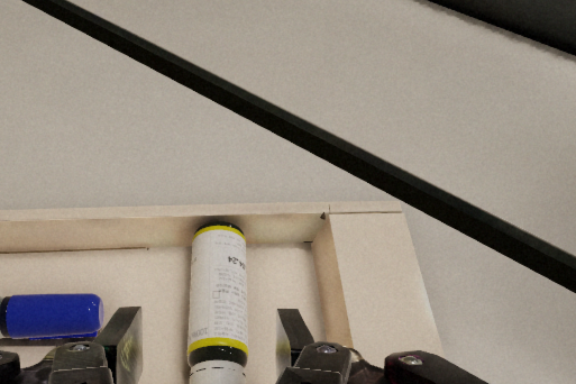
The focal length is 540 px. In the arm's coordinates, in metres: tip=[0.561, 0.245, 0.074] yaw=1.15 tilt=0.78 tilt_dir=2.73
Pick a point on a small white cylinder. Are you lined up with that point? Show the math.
Small white cylinder: at (212, 323)
Where the gripper would land if lowered straight down: (212, 370)
Offset right in the image ≈ -0.001 m
Offset up in the image ≈ 0.018 m
Image right, in the arm's axes = (cos(yaw), sin(yaw)) = (cos(1.15), sin(1.15)) = (0.408, 0.913)
Image up, in the arm's axes = (-sin(yaw), cos(yaw)) = (-0.913, 0.408)
Move = offset right × image right + offset up × image up = -0.001 × (0.408, 0.913) + 0.018 × (-0.913, 0.408) = (-0.017, 0.006) m
Target = tip + move = (0.561, 0.245) + (-0.017, 0.006) = (0.544, 0.251) m
Distance to move = √((-0.017)² + 0.006²) = 0.018 m
Lined up (within 0.02 m)? 0.018 < 0.02, so yes
